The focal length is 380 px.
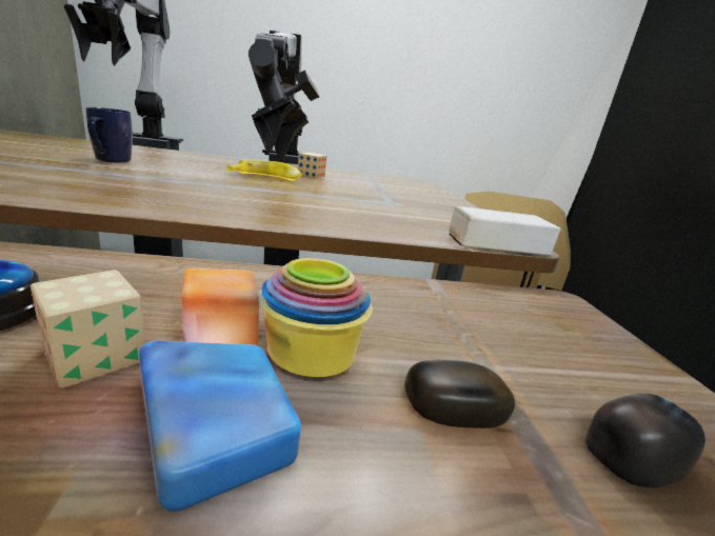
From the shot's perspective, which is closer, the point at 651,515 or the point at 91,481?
the point at 91,481

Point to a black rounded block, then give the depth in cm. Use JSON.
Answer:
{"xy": [449, 381], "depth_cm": 27.7}

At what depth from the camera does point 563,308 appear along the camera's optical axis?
0.509m

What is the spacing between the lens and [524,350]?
1.284 ft

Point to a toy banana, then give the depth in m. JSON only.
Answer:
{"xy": [244, 166], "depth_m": 0.890}

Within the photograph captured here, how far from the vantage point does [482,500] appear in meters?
0.222

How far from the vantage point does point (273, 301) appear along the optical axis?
284 millimetres

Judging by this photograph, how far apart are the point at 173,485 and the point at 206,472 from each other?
0.051 feet

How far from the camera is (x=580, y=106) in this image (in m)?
2.038

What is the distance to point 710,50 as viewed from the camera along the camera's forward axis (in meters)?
1.585

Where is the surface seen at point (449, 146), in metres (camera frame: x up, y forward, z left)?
(0.635, 2.033, -0.479)

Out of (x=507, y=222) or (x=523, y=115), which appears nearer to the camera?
(x=507, y=222)

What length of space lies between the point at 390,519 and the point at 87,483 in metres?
0.161

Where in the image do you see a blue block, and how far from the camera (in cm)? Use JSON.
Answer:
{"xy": [237, 420], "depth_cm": 21.2}

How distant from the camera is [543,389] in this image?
333 mm

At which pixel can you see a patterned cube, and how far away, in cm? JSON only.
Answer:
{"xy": [95, 331], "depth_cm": 25.5}

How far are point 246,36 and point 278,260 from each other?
106.0cm

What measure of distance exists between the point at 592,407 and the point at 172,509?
1.035ft

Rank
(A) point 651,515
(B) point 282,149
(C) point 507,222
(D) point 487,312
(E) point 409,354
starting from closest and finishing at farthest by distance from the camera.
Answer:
(A) point 651,515 < (E) point 409,354 < (D) point 487,312 < (C) point 507,222 < (B) point 282,149

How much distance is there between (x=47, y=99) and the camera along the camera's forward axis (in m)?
1.529

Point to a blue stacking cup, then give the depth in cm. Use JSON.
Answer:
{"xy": [354, 316], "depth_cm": 28.3}

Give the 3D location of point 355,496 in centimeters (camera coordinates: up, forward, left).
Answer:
(-12.8, 21.1, 0.1)
